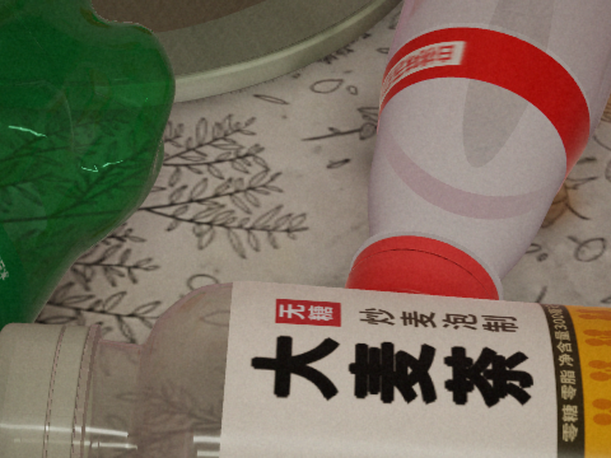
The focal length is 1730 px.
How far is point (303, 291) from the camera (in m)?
0.306
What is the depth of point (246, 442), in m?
0.282
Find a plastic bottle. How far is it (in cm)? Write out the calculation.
Location: (453, 110)
Edges: (378, 116), (582, 152)
Apparent size = √((582 − 378)² + (152 − 116)²) = 207 px
Actual size ≈ 4.6 cm
Depth = focal length × actual size / apparent size = 1730 × 4.6 / 207 = 38.4 cm
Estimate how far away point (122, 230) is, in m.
0.386
